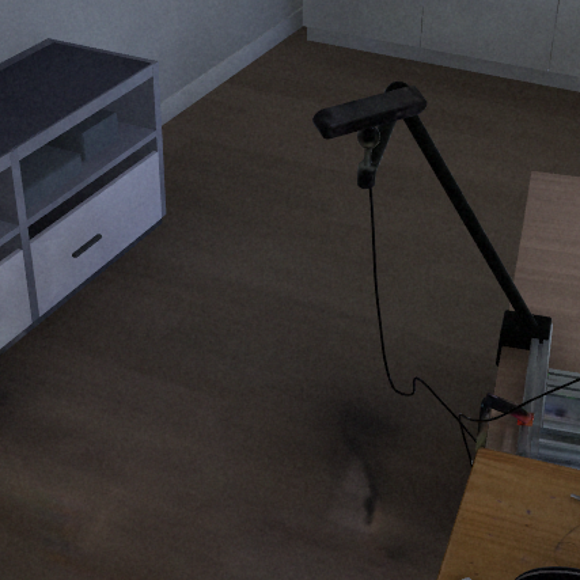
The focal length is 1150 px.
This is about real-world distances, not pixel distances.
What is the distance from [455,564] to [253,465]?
1582mm

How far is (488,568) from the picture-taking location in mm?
1436

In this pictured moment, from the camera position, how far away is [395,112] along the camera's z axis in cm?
161.3

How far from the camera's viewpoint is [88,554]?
2.713 meters

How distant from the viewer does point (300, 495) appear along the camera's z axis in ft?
9.504

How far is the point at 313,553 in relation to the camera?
2728mm

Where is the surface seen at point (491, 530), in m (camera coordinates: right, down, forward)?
(0.261, 0.313, 1.492)

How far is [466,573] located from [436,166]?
776 mm

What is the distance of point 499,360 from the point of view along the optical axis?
229.3 cm

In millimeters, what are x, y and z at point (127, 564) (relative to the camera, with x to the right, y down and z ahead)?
(-383, 645, 2690)

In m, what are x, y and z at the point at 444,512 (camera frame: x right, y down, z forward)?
(0.385, 0.554, 2.851)

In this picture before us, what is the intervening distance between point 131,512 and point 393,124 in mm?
1435

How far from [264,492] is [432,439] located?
1.633 feet

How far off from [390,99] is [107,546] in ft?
5.050

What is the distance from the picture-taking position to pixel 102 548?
107.58 inches

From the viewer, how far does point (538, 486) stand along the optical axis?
5.130ft

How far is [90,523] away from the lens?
2801 mm

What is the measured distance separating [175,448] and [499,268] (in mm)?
1224
